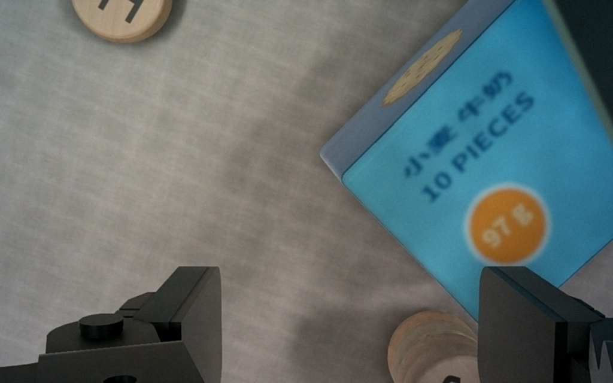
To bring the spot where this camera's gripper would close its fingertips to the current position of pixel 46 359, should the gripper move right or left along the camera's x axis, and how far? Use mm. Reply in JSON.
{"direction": "left", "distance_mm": 29}

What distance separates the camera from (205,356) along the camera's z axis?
110 mm

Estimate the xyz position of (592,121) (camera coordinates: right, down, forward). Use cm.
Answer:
(5.9, -1.4, 14.9)

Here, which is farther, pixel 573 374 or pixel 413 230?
pixel 413 230

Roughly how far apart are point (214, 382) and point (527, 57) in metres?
0.089

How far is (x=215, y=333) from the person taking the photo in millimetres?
121

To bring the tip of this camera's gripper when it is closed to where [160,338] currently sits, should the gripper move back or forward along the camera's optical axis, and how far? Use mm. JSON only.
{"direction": "back", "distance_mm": 33}

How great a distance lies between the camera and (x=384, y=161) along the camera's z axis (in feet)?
0.493

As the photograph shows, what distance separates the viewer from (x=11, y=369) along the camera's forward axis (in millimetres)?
86

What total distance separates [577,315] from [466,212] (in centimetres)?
5.9

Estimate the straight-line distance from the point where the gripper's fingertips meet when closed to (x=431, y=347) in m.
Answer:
0.054

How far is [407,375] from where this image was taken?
0.166 metres

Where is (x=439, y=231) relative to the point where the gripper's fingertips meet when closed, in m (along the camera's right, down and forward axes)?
(0.020, -0.015, 0.027)

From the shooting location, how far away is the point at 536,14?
147 mm

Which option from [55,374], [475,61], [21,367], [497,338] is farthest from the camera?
[475,61]

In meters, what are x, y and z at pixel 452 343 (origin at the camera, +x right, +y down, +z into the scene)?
(0.034, 0.035, 0.169)

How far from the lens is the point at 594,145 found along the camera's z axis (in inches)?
5.91

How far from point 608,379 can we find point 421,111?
9.5 cm

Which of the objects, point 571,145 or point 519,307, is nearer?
point 519,307

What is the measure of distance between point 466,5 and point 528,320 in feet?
0.359

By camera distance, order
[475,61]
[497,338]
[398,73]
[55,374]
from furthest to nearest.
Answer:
[398,73]
[475,61]
[497,338]
[55,374]

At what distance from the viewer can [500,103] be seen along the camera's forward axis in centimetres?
14.9

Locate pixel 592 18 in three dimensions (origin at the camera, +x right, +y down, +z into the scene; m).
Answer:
(0.058, -0.035, 0.147)

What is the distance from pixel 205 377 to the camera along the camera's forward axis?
11.0 centimetres

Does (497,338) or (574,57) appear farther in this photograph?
(574,57)

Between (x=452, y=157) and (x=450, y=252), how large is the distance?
2.0 centimetres
